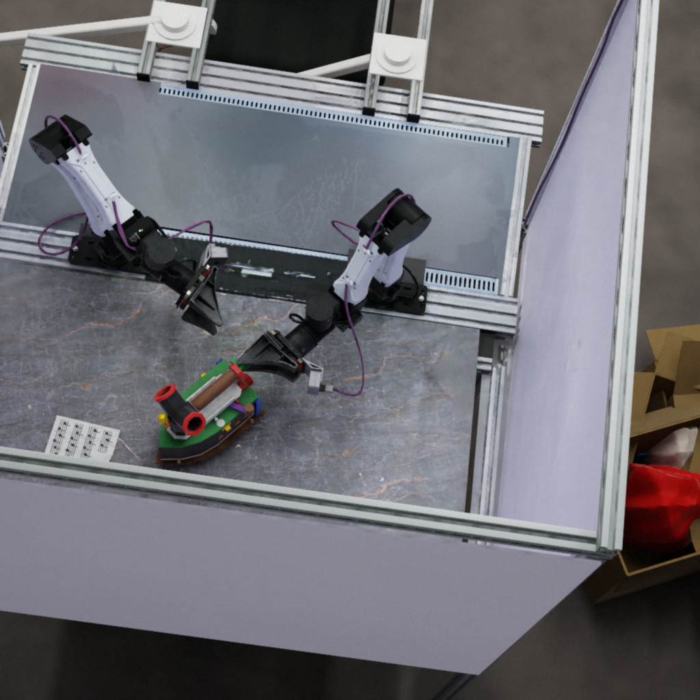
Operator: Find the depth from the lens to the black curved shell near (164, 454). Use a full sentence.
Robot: The black curved shell near (164, 454) sits 2.75m from the camera.
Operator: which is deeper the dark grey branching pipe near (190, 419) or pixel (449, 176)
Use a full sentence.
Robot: Between the dark grey branching pipe near (190, 419) and pixel (449, 176), the one lying at greater depth is pixel (449, 176).
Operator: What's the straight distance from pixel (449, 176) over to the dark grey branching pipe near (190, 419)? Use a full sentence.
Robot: distance from pixel (449, 176) to the dark grey branching pipe near (190, 419) is roughly 0.95m
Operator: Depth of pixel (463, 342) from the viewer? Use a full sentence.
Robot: The camera is separated from pixel (463, 342) by 2.97m.
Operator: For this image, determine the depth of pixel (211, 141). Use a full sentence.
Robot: From the lens, pixel (211, 141) is about 3.12m away.
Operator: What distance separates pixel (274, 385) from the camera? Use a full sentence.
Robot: Relative to the camera, pixel (274, 385) sits at a depth of 2.90m.
